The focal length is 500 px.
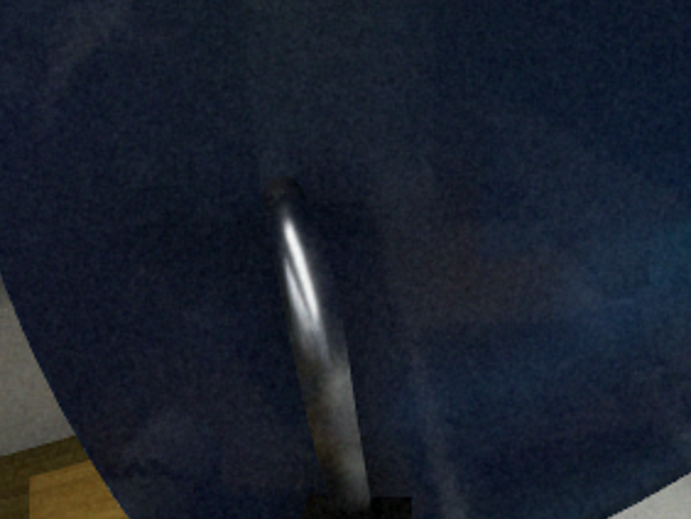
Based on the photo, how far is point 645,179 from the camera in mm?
92

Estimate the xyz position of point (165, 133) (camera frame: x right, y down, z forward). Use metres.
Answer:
(-0.027, -0.018, 0.068)

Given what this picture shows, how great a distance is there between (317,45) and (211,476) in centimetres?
8.7

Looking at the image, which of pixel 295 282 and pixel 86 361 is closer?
pixel 295 282

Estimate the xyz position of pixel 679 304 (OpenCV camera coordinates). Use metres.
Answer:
(0.090, 0.013, 0.113)

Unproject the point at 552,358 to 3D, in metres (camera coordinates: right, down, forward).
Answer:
(0.048, 0.024, 0.108)

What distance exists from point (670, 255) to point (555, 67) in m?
0.061

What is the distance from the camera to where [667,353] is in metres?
0.122

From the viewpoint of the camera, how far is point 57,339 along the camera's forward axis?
7.8 cm

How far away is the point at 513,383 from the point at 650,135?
0.064m

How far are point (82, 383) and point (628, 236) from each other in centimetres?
11.6

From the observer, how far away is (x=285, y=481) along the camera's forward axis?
105mm

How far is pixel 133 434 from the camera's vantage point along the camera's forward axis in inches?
3.55

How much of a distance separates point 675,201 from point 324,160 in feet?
0.267

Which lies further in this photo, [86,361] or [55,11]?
[86,361]

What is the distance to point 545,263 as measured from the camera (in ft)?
0.310

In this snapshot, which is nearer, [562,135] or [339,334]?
[339,334]

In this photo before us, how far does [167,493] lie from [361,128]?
0.286 feet

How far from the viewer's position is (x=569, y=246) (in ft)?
0.309

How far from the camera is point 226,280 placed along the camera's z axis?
81 millimetres

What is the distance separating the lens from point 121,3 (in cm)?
5.9
